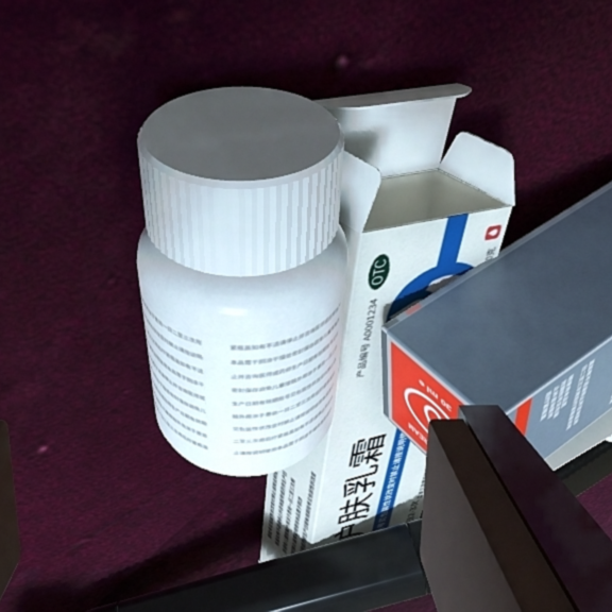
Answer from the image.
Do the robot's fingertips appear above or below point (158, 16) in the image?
Below.
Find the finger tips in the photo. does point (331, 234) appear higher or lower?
Higher.
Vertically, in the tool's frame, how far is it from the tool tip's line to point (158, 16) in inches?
2 inches up.
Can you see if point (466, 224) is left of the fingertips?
No.
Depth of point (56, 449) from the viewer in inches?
About 6 inches.
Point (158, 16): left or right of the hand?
Left.
